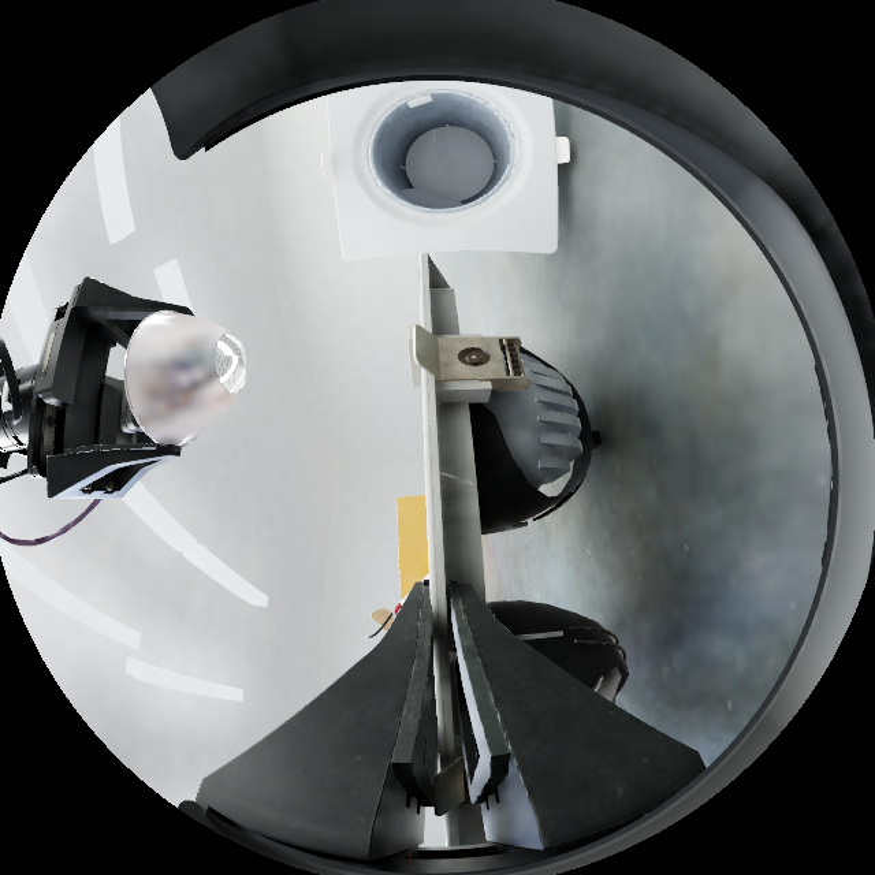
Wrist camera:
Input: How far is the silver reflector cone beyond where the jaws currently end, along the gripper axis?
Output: About 41 mm.
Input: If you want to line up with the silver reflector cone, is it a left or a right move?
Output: Left.
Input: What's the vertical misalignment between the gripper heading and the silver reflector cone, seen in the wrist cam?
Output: Up: 71 mm.
